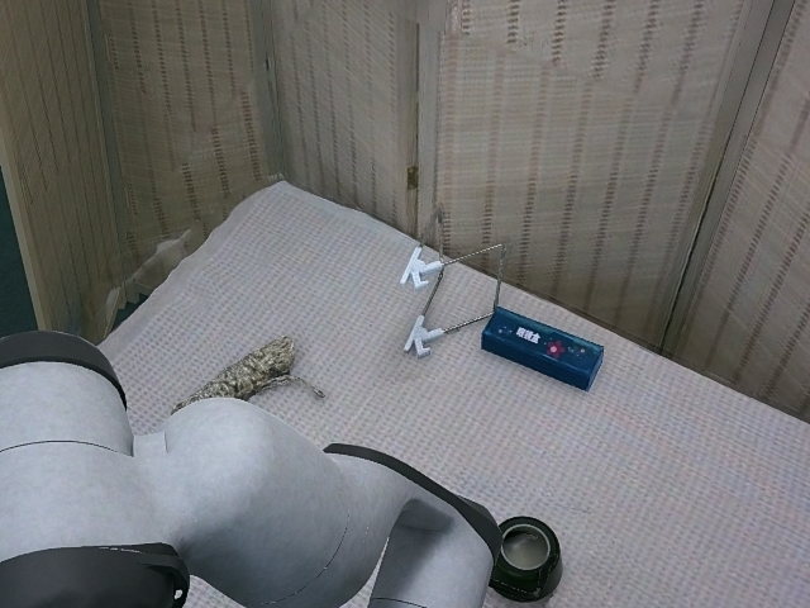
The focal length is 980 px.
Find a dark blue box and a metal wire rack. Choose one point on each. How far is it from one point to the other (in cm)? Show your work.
Dark blue box: pixel (554, 359), depth ~ 136.8 cm
Metal wire rack: pixel (414, 269), depth ~ 132.1 cm
Offset in the image plane ~ 23.3 cm
Depth offset = 136.8 - 132.1 = 4.7 cm
Distance = sqrt(offset in the image plane**2 + depth offset**2) = sqrt(23.3**2 + 4.7**2) = 23.8 cm
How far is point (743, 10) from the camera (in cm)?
122.0
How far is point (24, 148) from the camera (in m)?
1.67
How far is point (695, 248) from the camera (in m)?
1.53
